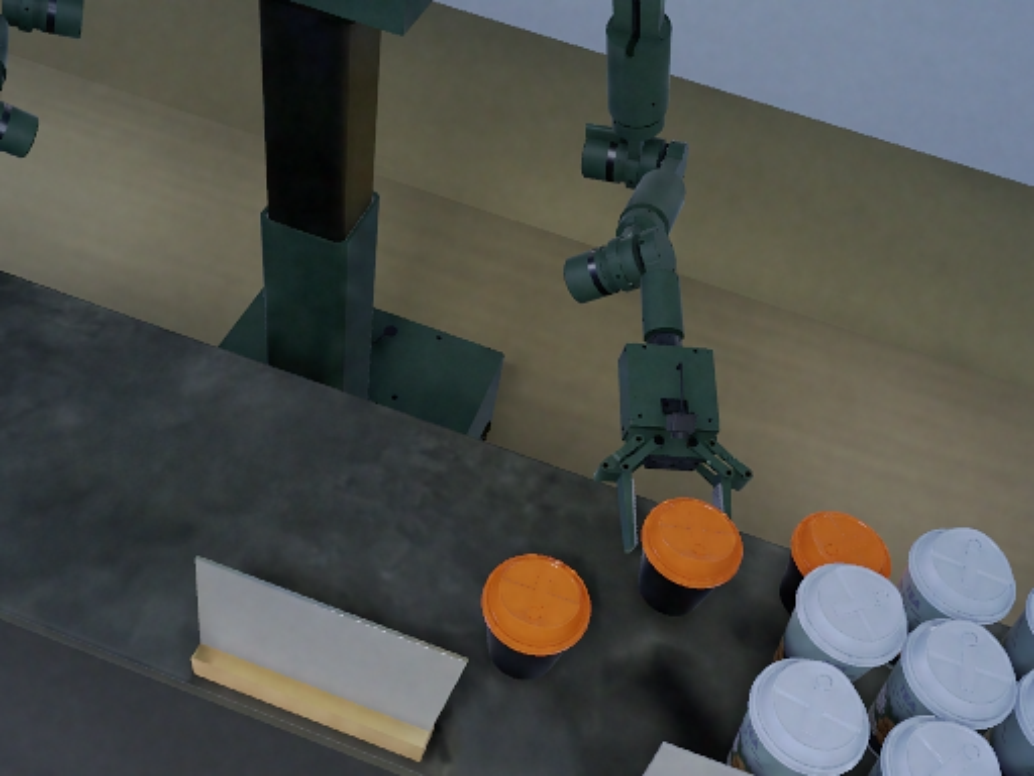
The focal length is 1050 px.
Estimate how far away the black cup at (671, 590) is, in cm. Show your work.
Real span ~ 6.0 cm
Endpoints: (640, 574), (698, 604)
Span in the image = sqrt((698 - 640)**2 + (604 - 574)**2) = 65 px
Distance from the camera = focal length * real span / span in the image = 1050 * 6.0 / 65 = 96.9 cm
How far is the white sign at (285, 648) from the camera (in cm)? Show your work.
Real span ~ 21.3 cm
Endpoints: (198, 615), (442, 709)
Span in the image = sqrt((442 - 198)**2 + (709 - 615)**2) = 261 px
Distance from the camera = focal length * real span / span in the image = 1050 * 21.3 / 261 = 85.7 cm
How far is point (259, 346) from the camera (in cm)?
215.4
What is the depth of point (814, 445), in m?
2.63
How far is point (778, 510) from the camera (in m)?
2.48
